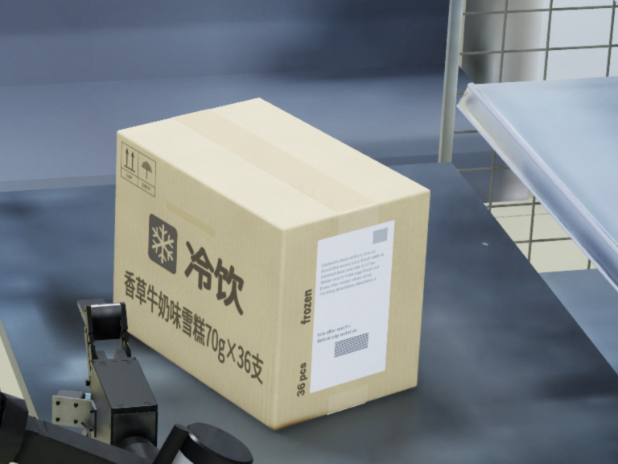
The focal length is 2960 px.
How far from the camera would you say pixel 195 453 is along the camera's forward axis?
2322mm

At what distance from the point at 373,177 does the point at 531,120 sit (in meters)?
0.705

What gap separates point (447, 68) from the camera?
368.5cm

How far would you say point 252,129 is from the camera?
9.893 ft

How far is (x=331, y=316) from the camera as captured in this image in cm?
287.2

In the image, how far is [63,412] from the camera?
8.406ft

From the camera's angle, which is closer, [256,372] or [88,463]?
[88,463]

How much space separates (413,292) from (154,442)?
0.509 meters

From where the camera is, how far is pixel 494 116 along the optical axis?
11.800 ft

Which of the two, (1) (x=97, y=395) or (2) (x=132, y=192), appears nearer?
(1) (x=97, y=395)

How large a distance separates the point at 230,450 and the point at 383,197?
587mm

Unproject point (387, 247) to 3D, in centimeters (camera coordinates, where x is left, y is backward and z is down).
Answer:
(-7.7, -288.6, 1.5)

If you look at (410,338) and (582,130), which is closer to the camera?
(410,338)

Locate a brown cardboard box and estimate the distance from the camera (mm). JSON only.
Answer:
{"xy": [317, 267], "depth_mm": 2837}

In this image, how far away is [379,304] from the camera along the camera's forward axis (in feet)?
9.538

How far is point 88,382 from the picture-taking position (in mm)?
2573

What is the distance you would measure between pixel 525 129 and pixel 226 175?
0.742 m

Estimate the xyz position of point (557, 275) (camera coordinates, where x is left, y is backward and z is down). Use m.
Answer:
(-0.321, -3.819, 0.057)
